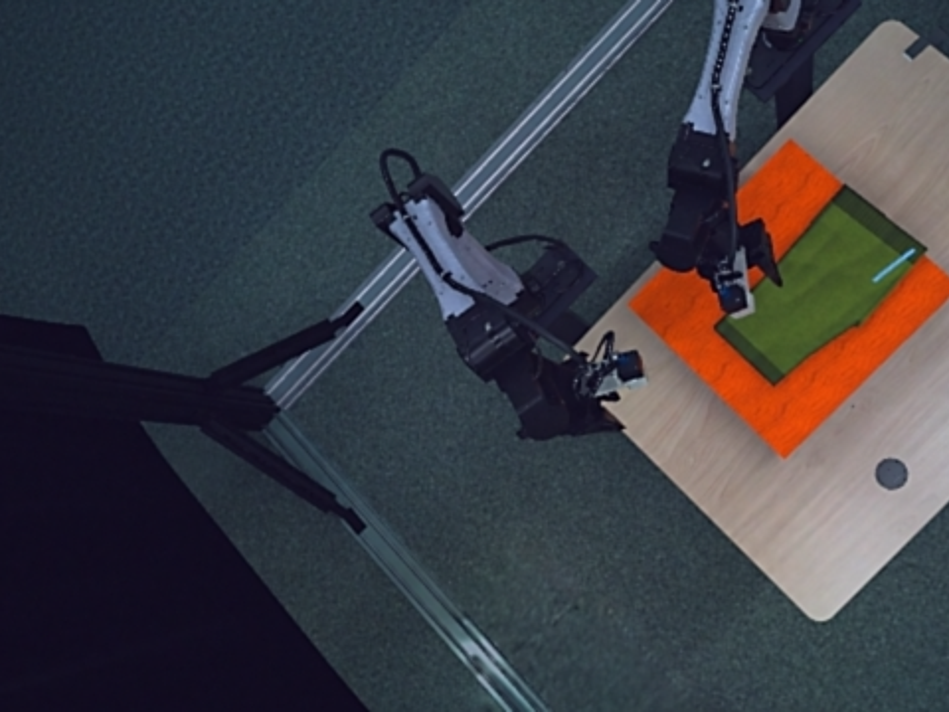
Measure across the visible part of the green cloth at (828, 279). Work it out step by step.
Real size ~ 29.6 cm
Edges: (751, 365), (886, 217)
Size in the image = sqrt((886 - 751)**2 + (365 - 217)**2) = 200 px
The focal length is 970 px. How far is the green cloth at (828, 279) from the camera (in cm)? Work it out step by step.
Distance from the camera = focal length * real size / size in the image = 970 * 29.6 / 200 = 143.6 cm
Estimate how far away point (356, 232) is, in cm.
247.7
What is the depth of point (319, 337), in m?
2.350
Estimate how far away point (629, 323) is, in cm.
161.5
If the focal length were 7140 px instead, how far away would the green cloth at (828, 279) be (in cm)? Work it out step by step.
Distance from the camera = focal length * real size / size in the image = 7140 * 29.6 / 200 = 1056.7 cm
